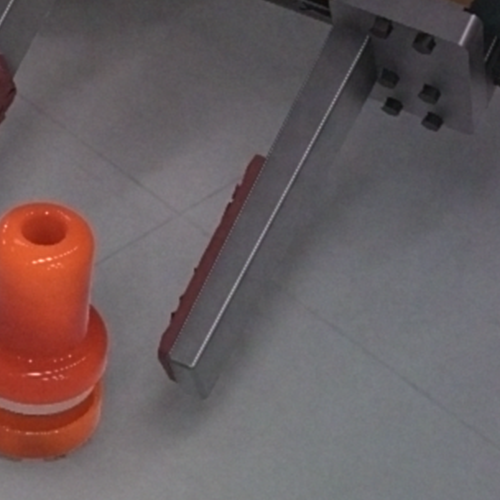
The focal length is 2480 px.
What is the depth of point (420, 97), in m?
0.442
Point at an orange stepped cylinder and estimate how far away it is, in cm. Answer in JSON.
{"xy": [48, 354], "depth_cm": 42.7}
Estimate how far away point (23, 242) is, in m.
0.416
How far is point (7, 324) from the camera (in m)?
0.424
